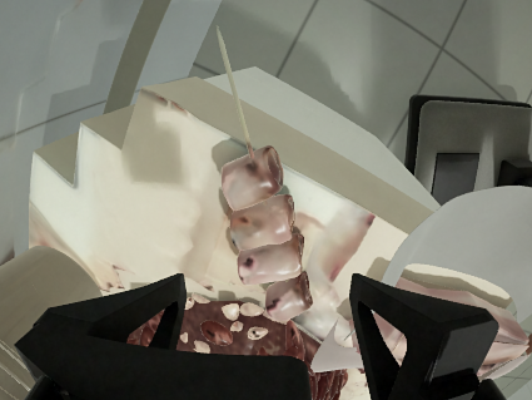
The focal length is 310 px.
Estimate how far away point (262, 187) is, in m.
0.209
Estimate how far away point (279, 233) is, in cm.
22.0
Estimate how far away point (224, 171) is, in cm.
21.5
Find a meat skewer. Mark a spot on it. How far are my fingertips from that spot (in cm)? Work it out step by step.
Where the fingertips would meet: pixel (267, 287), depth ≈ 13.8 cm
Meat skewer: pixel (254, 223), depth ≈ 22.0 cm
Ahead = object depth - fingertip depth = 22.0 - 13.8 = 8.2 cm
Right of the fingertips ≈ -1.0 cm
Down from the fingertips ≈ -1.6 cm
Straight-line distance = √(ahead² + right² + down²) = √(8.2² + (-1.0)² + (-1.6)²) = 8.4 cm
